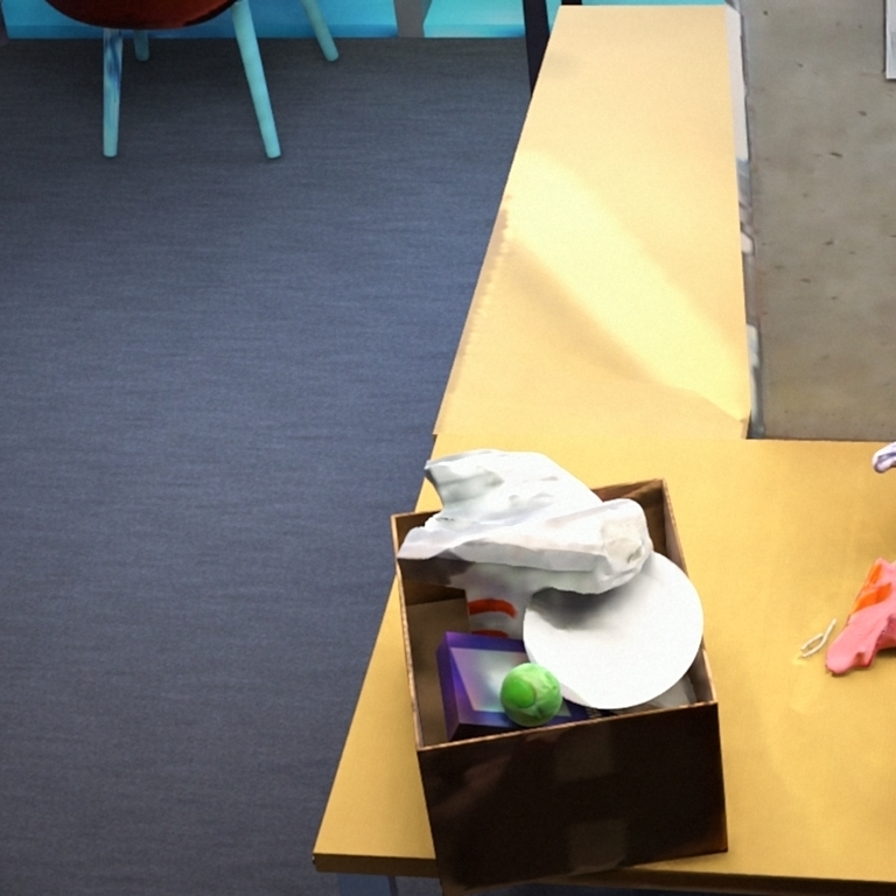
Width-wise, the green ball comes in at 0.08 metres.
